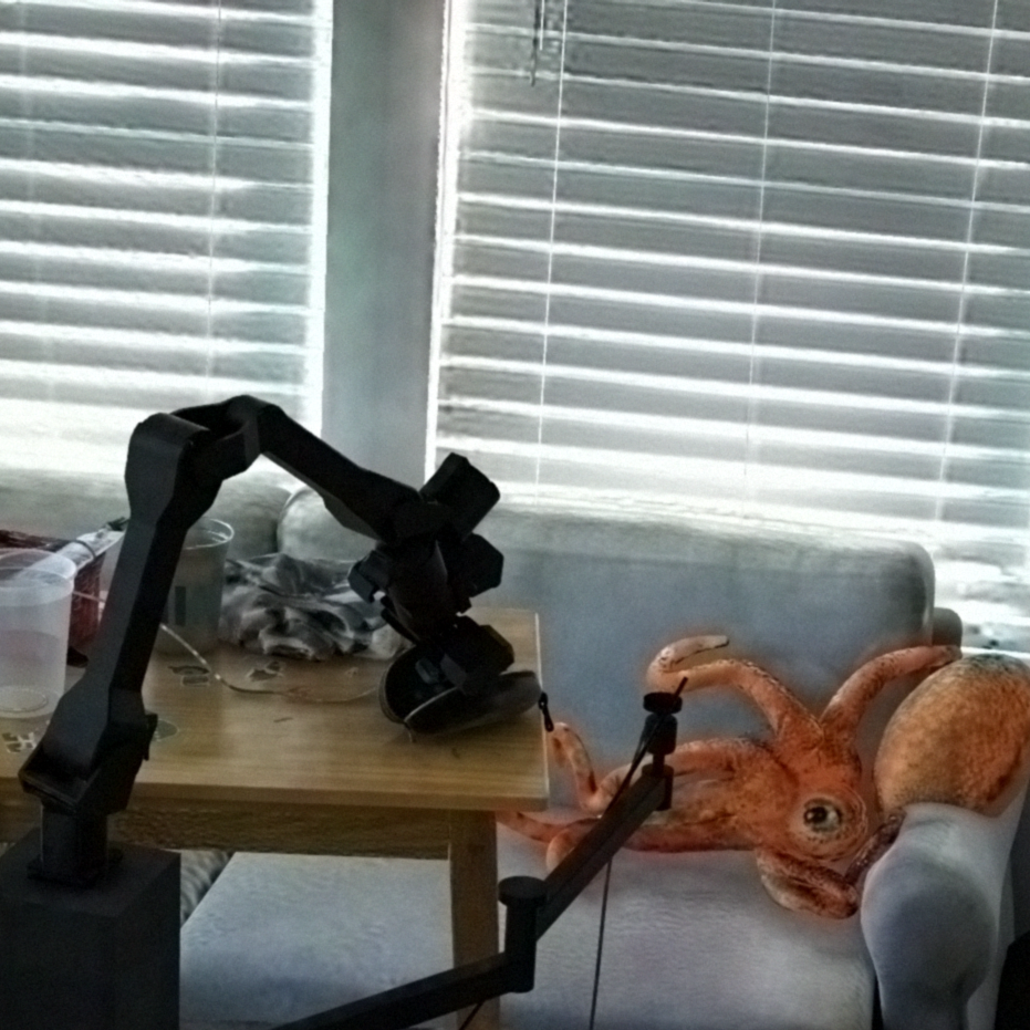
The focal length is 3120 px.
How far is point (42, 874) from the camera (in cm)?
267.3
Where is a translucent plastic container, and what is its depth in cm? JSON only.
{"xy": [27, 675], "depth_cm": 298.2}
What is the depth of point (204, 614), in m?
3.167
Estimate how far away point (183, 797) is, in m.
2.887
